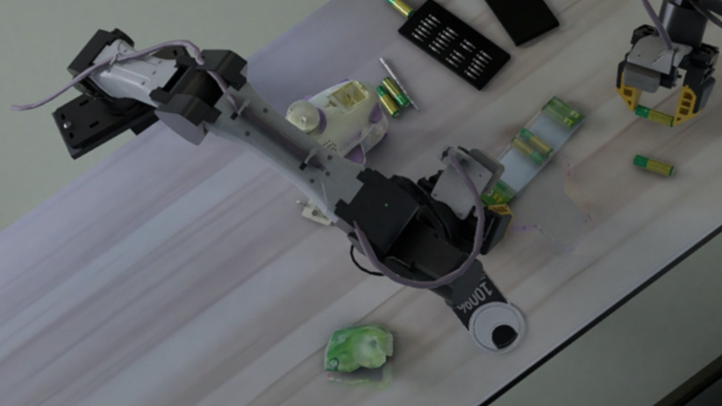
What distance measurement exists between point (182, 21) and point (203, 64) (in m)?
1.33

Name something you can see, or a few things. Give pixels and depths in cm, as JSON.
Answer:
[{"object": "green crumpled packaging", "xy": [363, 340], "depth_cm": 145.9}, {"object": "black case lid", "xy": [531, 17], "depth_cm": 160.2}, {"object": "black screwdriver bit case", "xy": [457, 49], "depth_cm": 161.0}]

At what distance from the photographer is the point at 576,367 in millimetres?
2154

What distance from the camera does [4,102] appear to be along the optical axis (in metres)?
2.67

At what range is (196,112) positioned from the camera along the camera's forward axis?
4.261ft

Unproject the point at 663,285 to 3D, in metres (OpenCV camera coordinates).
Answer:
(0.546, 0.149, 2.177)

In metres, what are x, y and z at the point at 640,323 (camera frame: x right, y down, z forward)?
(0.501, 0.215, 2.160)

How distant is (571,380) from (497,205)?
76.7 cm

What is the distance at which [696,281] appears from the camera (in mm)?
2167

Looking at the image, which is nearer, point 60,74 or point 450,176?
point 450,176

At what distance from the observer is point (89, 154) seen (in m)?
2.56

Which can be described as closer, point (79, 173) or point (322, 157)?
point (322, 157)

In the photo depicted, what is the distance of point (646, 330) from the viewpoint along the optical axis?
215.2 centimetres

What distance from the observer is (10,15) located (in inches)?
108.67

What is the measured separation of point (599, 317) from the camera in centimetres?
144.3

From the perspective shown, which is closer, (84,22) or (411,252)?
(411,252)

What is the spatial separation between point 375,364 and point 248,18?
1.33 metres

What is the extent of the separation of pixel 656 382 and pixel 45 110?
1.40m
